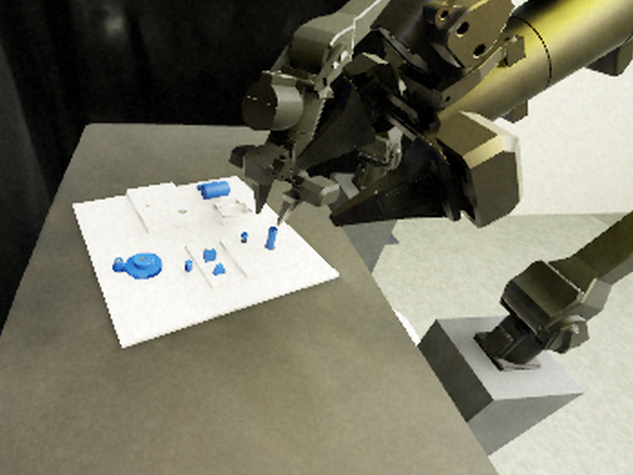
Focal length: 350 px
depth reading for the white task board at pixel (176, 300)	50.0 centimeters.
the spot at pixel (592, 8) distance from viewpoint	27.4 centimeters.
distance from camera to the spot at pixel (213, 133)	106.3 centimeters.
